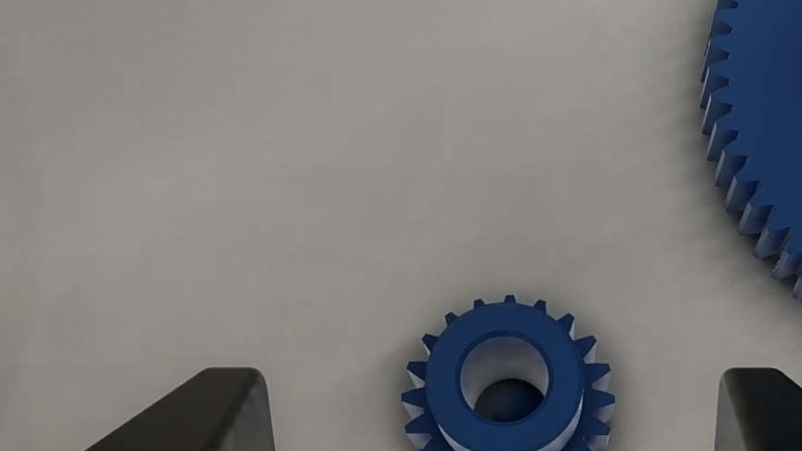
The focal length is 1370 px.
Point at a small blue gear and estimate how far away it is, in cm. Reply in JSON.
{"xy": [571, 371], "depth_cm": 13.2}
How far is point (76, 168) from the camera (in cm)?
15.8
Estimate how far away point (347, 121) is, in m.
0.16
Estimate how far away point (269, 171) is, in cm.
15.8
